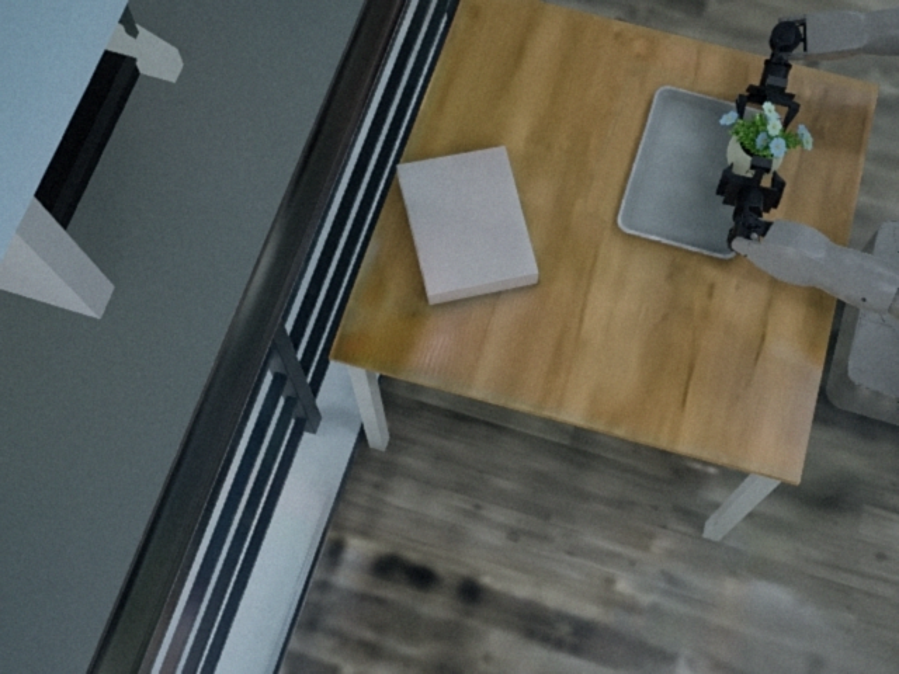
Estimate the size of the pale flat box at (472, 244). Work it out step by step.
Real size ≈ 32.6 cm
Opposite edges: (451, 156), (484, 293)
Size in pixels = √((484 - 451)² + (293 - 156)²) = 141 px
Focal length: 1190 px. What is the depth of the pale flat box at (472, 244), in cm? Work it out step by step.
Depth = focal length · real size / size in pixels = 1190 · 32.6 / 141 = 275.1 cm
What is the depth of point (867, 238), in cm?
348.3
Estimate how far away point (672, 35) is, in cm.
283.0
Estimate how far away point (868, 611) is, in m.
3.11
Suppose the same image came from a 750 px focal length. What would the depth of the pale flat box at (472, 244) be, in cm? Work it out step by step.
Depth = focal length · real size / size in pixels = 750 · 32.6 / 141 = 173.4 cm
